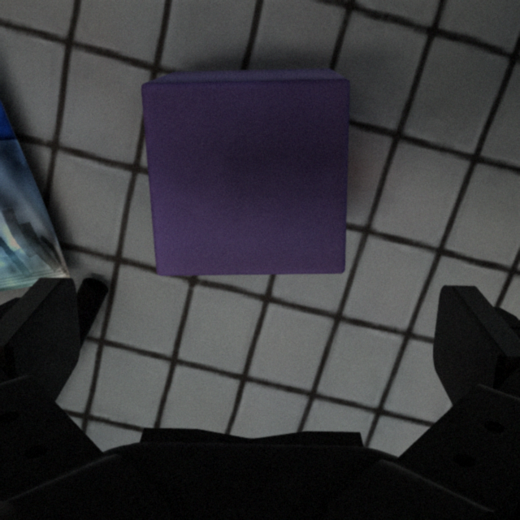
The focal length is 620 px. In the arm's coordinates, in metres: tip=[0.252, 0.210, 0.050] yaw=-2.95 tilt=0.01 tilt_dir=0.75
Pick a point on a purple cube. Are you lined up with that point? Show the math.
Purple cube: pixel (207, 158)
Where the gripper would land: (262, 221)
Offset right in the picture ≈ -0.020 m
Offset up in the picture ≈ 0.023 m
Picture right, in the arm's axes = (cos(yaw), sin(yaw)) = (cos(-2.95), sin(-2.95)) = (-0.982, -0.190)
Picture up, in the arm's axes = (-sin(yaw), cos(yaw)) = (0.190, -0.982)
Move = offset right × picture right + offset up × picture up = -0.020 × (-0.982, -0.190) + 0.023 × (0.190, -0.982) = (0.024, -0.019) m
Goal = tip + move = (0.252, 0.210) + (0.024, -0.019) = (0.276, 0.191) m
Length of the move = √(0.024² + (-0.019)²) = 0.031 m
Lined up (within 0.02 m)? 0.031 ≥ 0.02, so no
